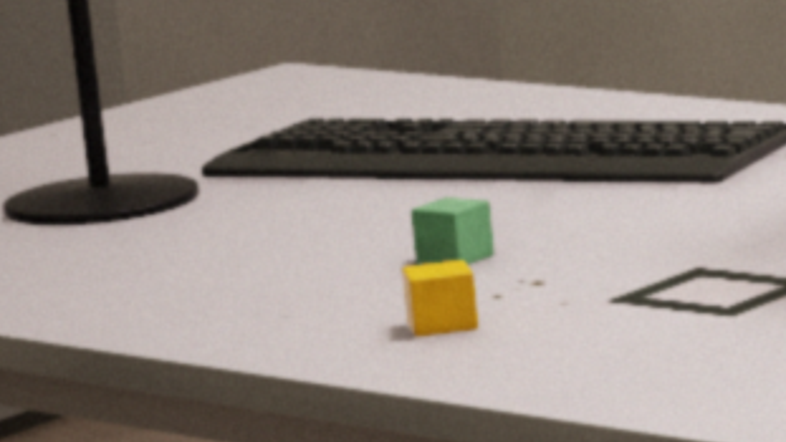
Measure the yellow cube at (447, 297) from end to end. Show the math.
True size ≈ 4.6 cm
Edge pixels: (404, 302), (475, 294)
Size in the image = sqrt((475 - 404)^2 + (302 - 294)^2) = 71 px
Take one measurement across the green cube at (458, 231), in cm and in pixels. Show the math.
True size ≈ 5.6 cm
Edge pixels: (412, 231), (492, 231)
Size in the image = 492 - 412 = 80 px
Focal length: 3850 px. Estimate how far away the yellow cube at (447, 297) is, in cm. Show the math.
Distance from the camera = focal length * true size / size in the image = 3850 * 4.6 / 71 = 249.4 cm
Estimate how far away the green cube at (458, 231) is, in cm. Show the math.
Distance from the camera = focal length * true size / size in the image = 3850 * 5.6 / 80 = 269.5 cm
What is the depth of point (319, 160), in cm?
302.8
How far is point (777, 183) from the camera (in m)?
2.874
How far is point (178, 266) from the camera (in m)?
2.747
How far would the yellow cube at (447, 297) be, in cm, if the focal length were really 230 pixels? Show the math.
Distance from the camera = focal length * true size / size in the image = 230 * 4.6 / 71 = 14.9 cm
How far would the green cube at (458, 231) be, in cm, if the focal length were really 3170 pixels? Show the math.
Distance from the camera = focal length * true size / size in the image = 3170 * 5.6 / 80 = 221.9 cm
